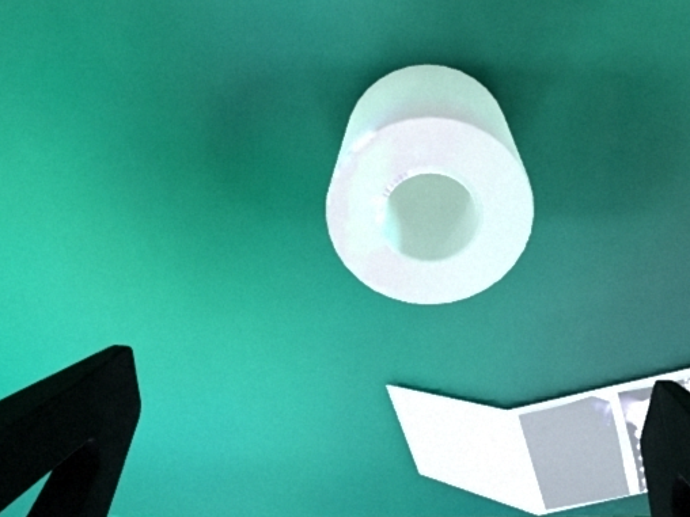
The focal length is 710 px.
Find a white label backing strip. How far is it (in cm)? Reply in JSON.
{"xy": [500, 470], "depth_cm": 31.0}
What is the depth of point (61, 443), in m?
0.091
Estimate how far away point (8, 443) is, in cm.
8.0
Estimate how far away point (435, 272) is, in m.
0.203
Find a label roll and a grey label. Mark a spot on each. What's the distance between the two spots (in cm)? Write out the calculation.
Label roll: at (443, 136), depth ≈ 18.7 cm
Grey label: at (583, 437), depth ≈ 30.0 cm
Difference in the image plane ≈ 13.4 cm
Depth difference = 30.0 - 18.7 = 11.3 cm
Total distance = √(difference in the image plane² + depth difference²) = √(13.4² + 11.3²) = 17.5 cm
